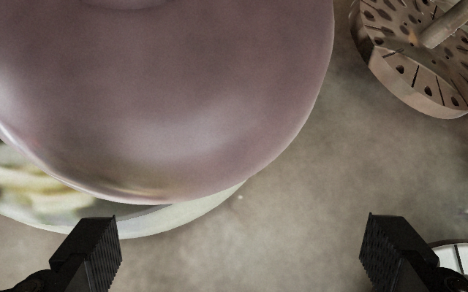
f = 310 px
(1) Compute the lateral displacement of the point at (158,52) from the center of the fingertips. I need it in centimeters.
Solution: 2.8 cm left to line up with the point at (158,52).
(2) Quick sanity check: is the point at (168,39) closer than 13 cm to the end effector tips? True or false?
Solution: True.
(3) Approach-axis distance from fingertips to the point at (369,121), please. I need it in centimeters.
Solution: That'd be 18.7 cm.
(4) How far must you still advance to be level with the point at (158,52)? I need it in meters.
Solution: 0.034 m more.
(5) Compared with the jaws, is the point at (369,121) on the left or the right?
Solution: Should be right.
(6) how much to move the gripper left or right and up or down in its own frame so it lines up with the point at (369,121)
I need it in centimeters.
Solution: Aligning the claw with the point at (369,121) in the gripper frame takes 12.0 cm right and 2.9 cm down.
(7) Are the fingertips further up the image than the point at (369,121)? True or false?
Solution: False.
